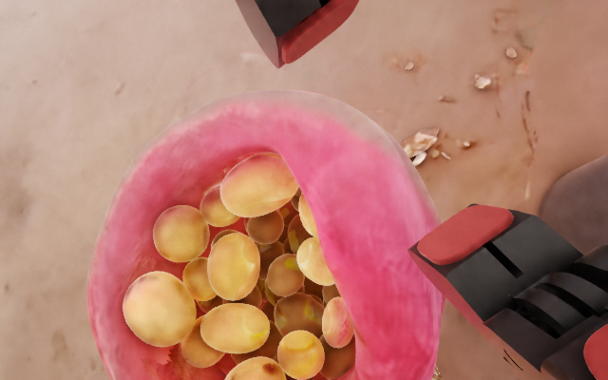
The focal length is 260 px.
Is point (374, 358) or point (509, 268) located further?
point (374, 358)

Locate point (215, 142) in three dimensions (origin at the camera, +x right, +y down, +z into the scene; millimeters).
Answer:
(-87, -46, 258)

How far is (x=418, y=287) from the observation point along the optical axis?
6.47 inches

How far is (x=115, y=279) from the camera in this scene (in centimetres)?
26.1

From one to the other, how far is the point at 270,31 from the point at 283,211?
318 mm

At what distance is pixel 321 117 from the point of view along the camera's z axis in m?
0.188

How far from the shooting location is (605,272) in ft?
0.228

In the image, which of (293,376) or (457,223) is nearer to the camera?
(457,223)

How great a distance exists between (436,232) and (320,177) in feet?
0.251

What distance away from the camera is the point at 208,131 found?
0.249m

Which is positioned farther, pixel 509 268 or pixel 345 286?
pixel 345 286

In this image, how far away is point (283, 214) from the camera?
390 millimetres

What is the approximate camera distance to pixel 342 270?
175 mm

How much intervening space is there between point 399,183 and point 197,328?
25.4 centimetres

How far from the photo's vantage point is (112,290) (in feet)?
0.844

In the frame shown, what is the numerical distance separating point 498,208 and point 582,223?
40.5 centimetres

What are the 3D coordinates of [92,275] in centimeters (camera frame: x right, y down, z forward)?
(-20.4, 8.3, 25.3)
